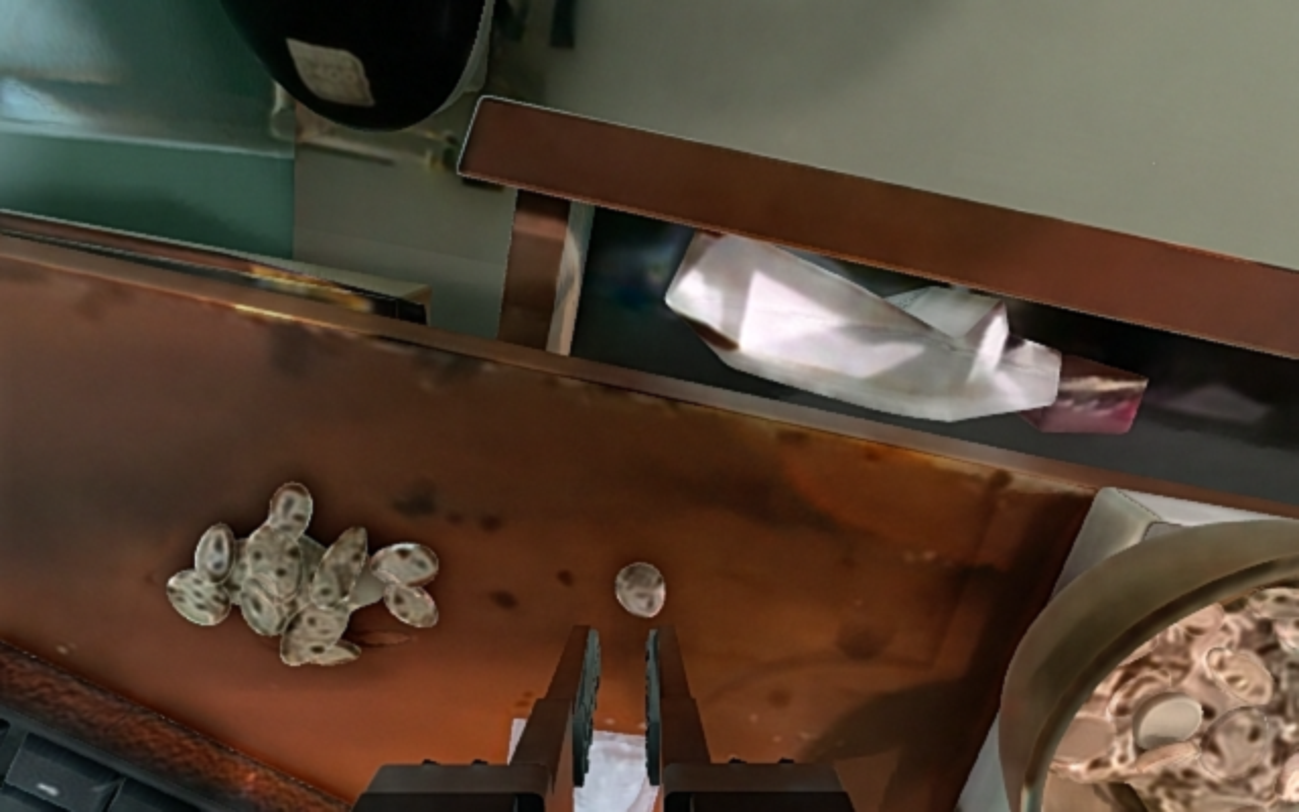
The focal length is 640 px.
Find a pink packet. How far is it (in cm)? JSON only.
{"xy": [1082, 400], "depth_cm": 26.4}
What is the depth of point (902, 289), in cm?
29.8
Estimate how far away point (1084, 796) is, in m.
0.16
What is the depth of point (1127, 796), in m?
0.16
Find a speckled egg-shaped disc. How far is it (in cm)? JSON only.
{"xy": [648, 583], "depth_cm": 18.1}
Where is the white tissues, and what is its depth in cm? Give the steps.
Position in the image: (861, 342)
Edge pixels: (667, 288), (1057, 383)
Size in pixels = √((1057 − 667)² + (383 − 288)²) = 401 px
True size ≈ 15.9 cm
Depth = focal length × true size / size in pixels = 640 × 15.9 / 401 = 25.4 cm
